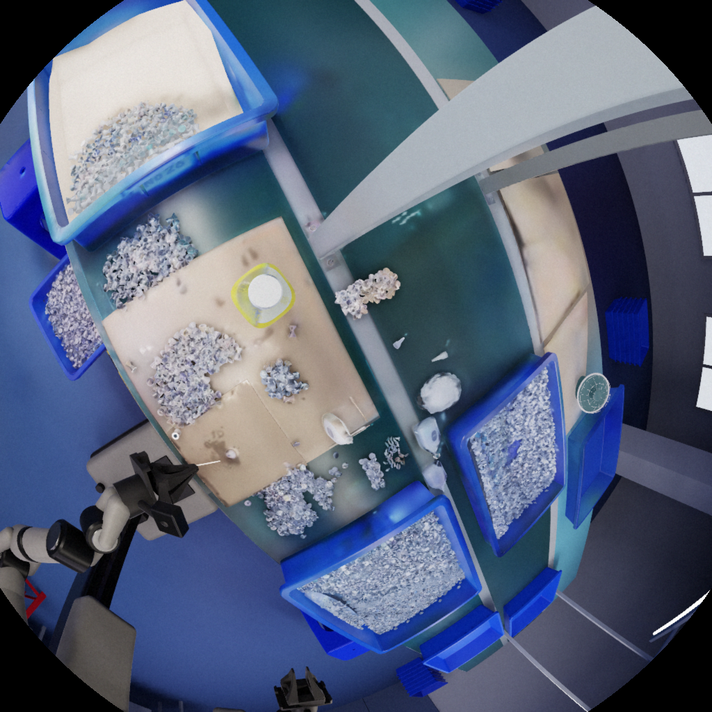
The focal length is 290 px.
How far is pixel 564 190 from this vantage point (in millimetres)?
698

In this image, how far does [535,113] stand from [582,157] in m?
0.475

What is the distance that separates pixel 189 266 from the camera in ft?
1.337

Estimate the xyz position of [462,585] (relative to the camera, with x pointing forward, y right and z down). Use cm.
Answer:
(75.7, 37.2, 80.6)

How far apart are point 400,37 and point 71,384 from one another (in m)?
1.790

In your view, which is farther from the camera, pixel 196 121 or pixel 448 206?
pixel 448 206

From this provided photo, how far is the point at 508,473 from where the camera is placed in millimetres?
741

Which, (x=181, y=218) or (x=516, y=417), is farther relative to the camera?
(x=516, y=417)

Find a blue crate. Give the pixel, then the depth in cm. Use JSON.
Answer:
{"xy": [489, 400], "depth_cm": 63.0}

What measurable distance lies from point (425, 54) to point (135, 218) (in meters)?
0.826

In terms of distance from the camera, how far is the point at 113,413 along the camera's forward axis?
986 mm

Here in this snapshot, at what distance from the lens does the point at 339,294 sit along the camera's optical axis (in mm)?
485

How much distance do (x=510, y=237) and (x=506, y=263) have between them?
0.075 m

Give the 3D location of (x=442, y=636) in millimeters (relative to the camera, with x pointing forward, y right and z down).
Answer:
(854, 394, 1278)

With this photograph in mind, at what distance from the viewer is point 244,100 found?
0.373 meters

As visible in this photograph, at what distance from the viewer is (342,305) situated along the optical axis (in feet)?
1.633

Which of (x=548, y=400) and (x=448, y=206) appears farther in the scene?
(x=548, y=400)

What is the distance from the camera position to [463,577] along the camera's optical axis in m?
0.773
